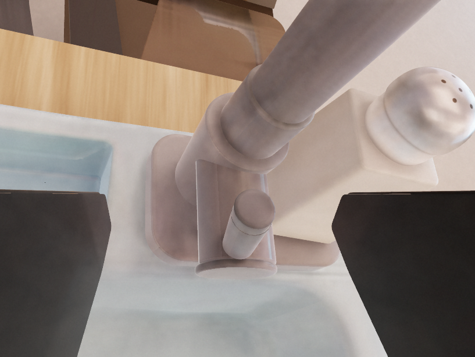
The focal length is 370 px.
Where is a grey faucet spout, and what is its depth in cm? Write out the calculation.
Pixel: (310, 67)
Endpoints: (290, 24), (346, 84)
Apparent span = sqrt((346 - 290)^2 + (84 - 24)^2) = 82 px
Actual span ≈ 1.9 cm
Distance from the camera = focal length * actual span / apparent span = 370 * 1.9 / 82 = 8.6 cm
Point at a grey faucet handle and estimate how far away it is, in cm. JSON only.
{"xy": [243, 218], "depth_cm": 7.5}
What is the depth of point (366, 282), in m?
0.077
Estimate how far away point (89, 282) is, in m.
0.076
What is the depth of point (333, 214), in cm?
13.2
